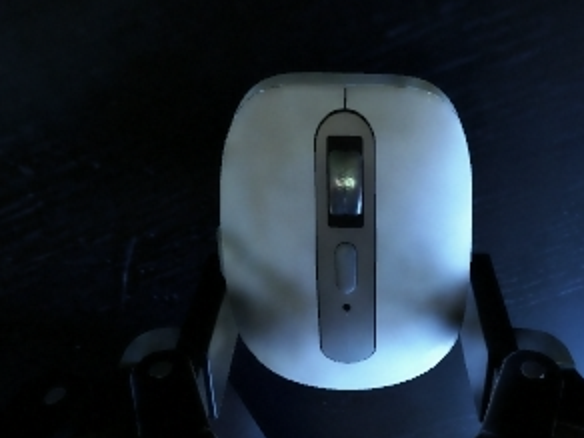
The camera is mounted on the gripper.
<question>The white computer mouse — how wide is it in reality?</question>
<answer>Approximately 0.058 m.</answer>
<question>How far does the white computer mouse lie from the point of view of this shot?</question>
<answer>Approximately 0.136 m.</answer>
